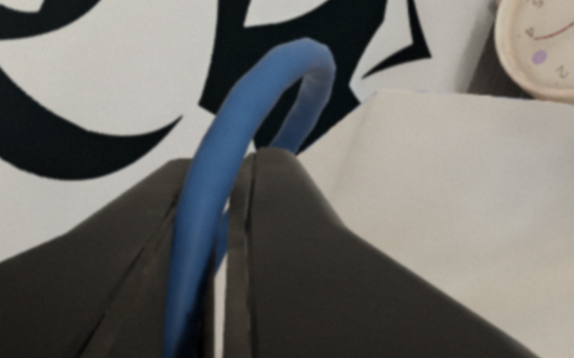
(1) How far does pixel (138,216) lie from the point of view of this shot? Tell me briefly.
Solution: Looks like 8.7 cm.
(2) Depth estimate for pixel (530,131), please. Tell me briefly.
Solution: Roughly 28.7 cm from the viewpoint.
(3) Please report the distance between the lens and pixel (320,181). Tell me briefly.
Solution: Pixel (320,181) sits about 26.8 cm away.
